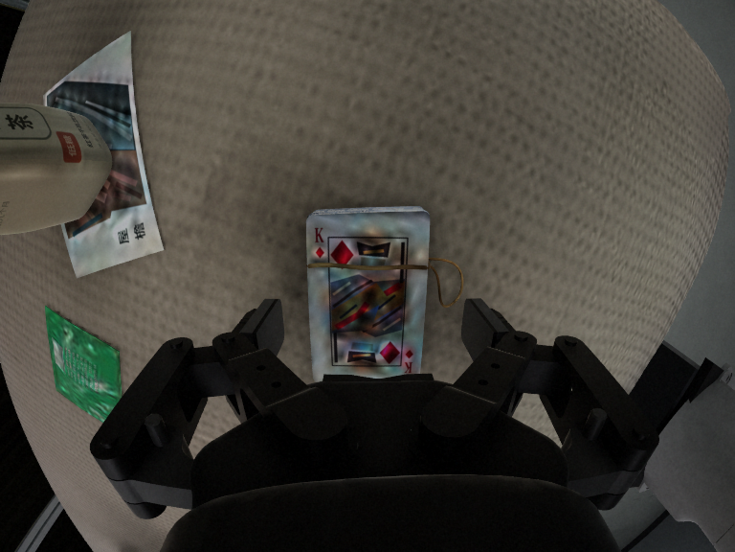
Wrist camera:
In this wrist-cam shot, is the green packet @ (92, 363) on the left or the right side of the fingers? left
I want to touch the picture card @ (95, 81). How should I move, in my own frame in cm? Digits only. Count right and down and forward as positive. -17.0, -14.0, 1.4
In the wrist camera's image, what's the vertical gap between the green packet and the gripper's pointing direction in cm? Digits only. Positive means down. 5.4
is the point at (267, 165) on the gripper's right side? No.
